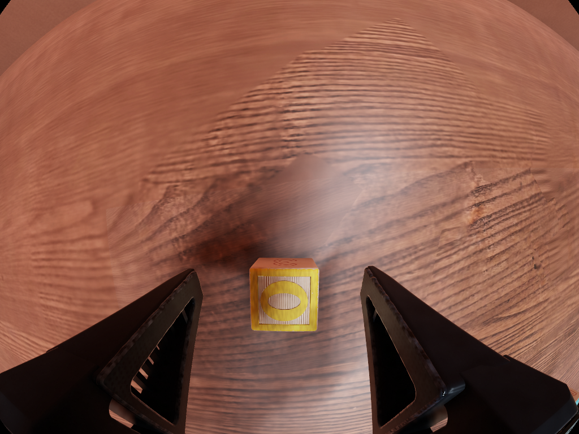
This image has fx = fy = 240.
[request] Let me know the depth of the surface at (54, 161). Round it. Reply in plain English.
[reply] Close to 13 cm.
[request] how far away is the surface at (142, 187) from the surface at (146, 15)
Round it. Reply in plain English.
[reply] It comes to 17 cm.
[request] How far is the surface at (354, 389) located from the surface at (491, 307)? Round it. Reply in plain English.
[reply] Looks like 12 cm.
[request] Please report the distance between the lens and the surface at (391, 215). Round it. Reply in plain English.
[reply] The depth is 13 cm.
